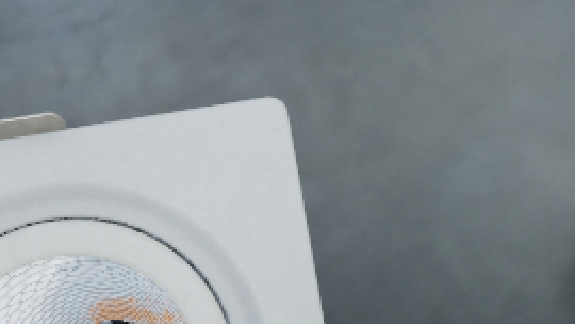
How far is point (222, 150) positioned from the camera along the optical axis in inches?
8.62

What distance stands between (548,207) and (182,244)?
15.8cm

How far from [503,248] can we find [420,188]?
0.131 feet

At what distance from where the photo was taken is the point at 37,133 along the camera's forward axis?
0.221m

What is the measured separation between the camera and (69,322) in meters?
0.253

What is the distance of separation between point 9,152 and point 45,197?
0.015 metres

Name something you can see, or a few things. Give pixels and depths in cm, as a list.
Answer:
- white ring (28,244): 21.8 cm

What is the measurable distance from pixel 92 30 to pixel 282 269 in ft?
0.515

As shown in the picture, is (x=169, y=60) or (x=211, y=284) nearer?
(x=211, y=284)

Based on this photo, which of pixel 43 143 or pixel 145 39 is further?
pixel 145 39

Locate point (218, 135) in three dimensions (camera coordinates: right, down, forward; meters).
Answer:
(-0.019, -0.007, 0.220)

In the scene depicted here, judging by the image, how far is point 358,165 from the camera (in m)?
0.312

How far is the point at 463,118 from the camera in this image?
313mm

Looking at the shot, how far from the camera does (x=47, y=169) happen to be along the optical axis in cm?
21.9

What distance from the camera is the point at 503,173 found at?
30.9 centimetres

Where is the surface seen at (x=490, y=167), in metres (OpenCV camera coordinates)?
(0.080, 0.002, 0.309)

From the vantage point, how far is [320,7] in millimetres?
323

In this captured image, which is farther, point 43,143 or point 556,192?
point 556,192
